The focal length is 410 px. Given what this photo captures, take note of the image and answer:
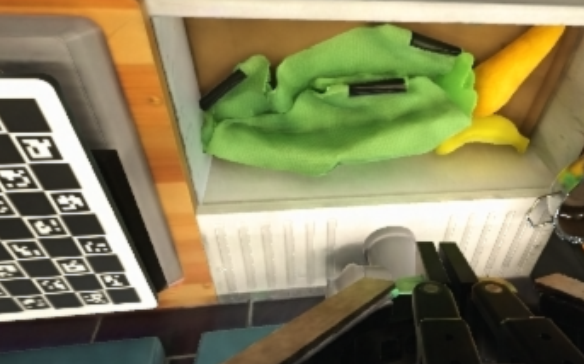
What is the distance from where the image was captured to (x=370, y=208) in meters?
0.334

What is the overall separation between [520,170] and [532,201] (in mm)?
40

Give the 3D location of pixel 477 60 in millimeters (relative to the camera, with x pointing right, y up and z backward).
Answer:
(166, 108, -335)

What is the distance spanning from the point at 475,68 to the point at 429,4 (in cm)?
11.6

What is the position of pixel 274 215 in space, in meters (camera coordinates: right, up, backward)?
(-0.010, -0.027, -0.337)

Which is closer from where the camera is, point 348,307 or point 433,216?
point 348,307

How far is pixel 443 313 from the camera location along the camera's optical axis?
0.103 metres

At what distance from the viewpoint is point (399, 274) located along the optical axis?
12.39 inches

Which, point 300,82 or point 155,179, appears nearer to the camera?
point 155,179

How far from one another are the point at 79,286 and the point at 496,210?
13.17 inches

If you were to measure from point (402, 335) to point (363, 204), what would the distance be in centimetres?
22.5

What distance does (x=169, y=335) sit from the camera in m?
0.388

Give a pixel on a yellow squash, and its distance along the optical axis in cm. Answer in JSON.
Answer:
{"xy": [491, 84], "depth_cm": 31.2}

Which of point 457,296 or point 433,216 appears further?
point 433,216

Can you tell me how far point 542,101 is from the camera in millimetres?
360

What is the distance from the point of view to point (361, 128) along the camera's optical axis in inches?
13.73

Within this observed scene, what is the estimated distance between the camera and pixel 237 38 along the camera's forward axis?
1.068 ft

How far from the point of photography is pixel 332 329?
98 mm

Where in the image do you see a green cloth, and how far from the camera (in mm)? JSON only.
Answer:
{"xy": [390, 101], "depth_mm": 340}

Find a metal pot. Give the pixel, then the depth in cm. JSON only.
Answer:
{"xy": [579, 216], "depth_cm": 34.0}
